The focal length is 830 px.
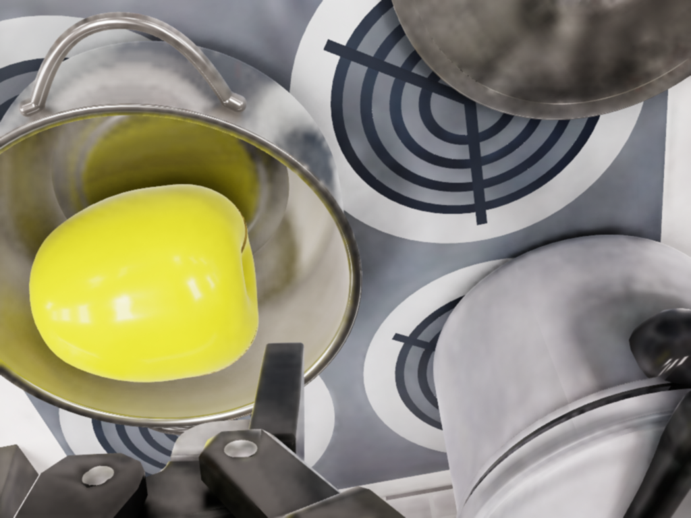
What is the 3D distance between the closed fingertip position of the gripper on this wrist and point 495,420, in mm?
105

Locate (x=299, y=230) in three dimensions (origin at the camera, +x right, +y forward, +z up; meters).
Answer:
(-0.017, 0.297, 0.010)

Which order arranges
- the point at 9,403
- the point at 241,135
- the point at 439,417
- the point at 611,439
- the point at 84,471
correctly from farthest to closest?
the point at 439,417, the point at 9,403, the point at 611,439, the point at 241,135, the point at 84,471

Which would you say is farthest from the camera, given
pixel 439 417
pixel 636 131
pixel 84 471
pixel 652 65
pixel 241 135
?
pixel 439 417

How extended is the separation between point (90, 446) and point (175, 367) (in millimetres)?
137

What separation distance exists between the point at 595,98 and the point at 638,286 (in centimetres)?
6.5

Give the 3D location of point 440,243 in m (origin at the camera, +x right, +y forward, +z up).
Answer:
(0.035, 0.308, 0.006)

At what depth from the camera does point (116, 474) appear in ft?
0.360

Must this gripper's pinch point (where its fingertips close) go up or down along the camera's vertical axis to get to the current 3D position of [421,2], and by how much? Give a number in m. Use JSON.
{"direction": "up", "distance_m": 0.097}

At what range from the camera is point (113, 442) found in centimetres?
36.5

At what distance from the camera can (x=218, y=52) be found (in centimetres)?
24.4

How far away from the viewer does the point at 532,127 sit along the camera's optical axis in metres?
0.279

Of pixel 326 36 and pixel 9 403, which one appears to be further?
pixel 9 403

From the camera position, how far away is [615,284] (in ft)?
0.921

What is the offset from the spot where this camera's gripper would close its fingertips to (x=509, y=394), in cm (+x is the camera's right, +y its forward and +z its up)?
(2.3, 9.9, -2.2)

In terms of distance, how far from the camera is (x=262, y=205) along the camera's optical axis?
29.0 centimetres

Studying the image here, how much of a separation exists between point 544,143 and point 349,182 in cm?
6.8

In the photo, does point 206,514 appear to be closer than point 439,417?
Yes

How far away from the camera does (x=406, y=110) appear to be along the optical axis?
27.2 centimetres

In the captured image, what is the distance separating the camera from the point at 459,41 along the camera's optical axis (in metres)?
0.249

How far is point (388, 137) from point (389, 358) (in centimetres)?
10.5

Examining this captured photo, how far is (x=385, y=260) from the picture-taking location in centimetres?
31.1

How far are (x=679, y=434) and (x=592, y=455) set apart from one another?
25 mm

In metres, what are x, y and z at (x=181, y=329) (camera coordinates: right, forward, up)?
(-0.048, 0.244, -0.021)

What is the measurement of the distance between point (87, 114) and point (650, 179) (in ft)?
0.642

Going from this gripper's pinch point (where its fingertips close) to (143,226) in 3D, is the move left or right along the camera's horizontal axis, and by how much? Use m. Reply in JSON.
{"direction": "left", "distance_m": 0.091}

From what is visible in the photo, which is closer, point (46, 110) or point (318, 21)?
point (46, 110)
